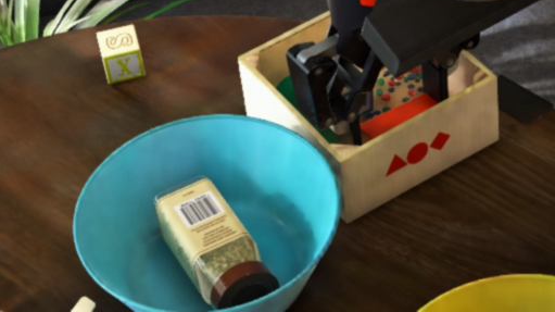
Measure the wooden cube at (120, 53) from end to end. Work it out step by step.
Real size ≈ 4.0 cm
Opposite edges: (114, 28), (127, 79)
Size in pixels = √((127 − 114)² + (79 − 28)²) = 53 px
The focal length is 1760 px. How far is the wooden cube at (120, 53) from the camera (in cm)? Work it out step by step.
Depth = focal length × real size / size in pixels = 1760 × 4.0 / 53 = 132.8 cm
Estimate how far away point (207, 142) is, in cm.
122.0
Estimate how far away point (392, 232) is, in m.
1.207
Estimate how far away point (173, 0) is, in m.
2.418
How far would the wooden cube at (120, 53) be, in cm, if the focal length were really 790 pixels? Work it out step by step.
Depth = focal length × real size / size in pixels = 790 × 4.0 / 53 = 59.6 cm
